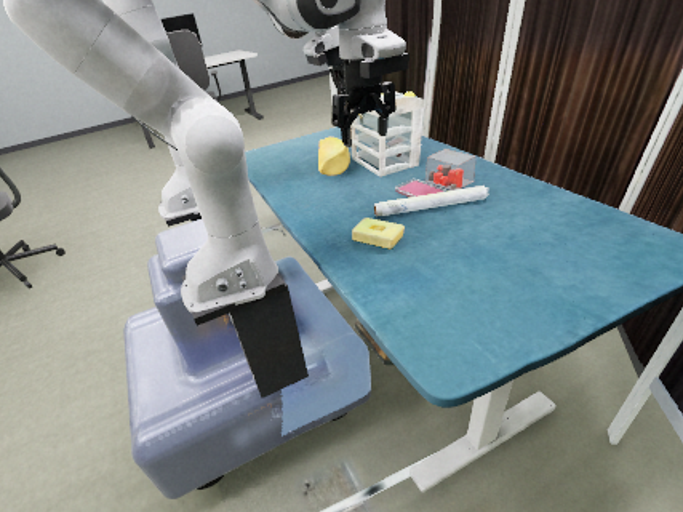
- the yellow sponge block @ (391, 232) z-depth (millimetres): 915
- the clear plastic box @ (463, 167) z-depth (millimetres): 1103
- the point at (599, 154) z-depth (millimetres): 1326
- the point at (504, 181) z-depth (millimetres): 1149
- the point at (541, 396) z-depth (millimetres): 1346
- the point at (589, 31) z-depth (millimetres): 1210
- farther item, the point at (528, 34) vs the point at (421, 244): point at (528, 34)
